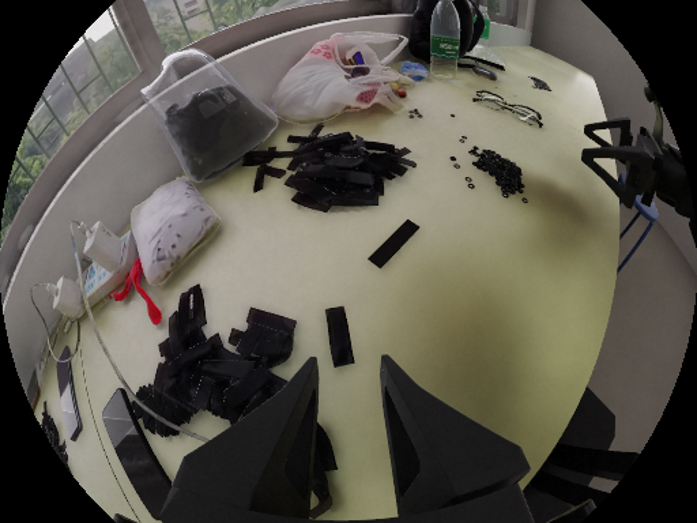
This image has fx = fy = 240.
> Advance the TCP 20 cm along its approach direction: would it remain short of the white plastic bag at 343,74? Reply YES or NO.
YES
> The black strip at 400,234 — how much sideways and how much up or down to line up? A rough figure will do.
Lining up the fingers on the black strip at 400,234 means moving them 5 cm to the right and 3 cm up.
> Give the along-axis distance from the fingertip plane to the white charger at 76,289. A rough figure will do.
Moving straight along its axis, the tool tip reaches the level of the white charger at 76,289 after 10 cm.
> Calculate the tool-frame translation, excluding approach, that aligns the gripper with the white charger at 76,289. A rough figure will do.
The sideways and vertical offset from the gripper's axis to the white charger at 76,289 is 43 cm to the left and 3 cm down.
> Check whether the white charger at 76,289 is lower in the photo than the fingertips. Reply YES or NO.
NO.
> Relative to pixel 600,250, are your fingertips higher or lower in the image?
In the image, the fingertips appear lower than pixel 600,250.
